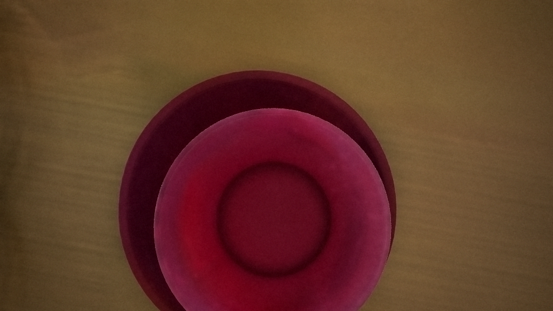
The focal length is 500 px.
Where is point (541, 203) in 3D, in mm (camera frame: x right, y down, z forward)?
(142, 26, 269)

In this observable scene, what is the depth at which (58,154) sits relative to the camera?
0.892 ft

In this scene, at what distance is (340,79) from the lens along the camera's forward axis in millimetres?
275

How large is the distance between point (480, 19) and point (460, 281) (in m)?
0.143

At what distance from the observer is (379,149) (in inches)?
8.38

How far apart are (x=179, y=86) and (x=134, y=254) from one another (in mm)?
103

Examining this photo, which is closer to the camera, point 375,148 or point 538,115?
point 375,148

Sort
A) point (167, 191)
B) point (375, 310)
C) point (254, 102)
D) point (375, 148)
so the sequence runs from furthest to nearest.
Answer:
point (375, 310), point (254, 102), point (375, 148), point (167, 191)

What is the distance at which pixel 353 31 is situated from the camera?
0.911ft

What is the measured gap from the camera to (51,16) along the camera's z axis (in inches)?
10.96

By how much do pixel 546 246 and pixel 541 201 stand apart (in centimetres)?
2.4

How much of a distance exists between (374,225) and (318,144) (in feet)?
0.114

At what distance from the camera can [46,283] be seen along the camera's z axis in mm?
266

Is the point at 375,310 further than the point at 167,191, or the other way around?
the point at 375,310

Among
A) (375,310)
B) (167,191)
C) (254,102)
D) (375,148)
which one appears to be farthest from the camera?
(375,310)

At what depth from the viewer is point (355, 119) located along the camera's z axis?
8.43 inches

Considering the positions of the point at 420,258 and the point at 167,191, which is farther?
the point at 420,258

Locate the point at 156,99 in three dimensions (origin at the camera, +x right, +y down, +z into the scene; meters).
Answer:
(-0.066, -0.031, 0.274)

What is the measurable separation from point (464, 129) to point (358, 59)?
0.069 metres

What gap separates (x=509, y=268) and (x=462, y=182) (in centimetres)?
5.1

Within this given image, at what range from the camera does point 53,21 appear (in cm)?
27.8

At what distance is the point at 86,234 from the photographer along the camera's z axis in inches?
10.56

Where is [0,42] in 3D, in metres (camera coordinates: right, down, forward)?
(-0.152, -0.062, 0.277)
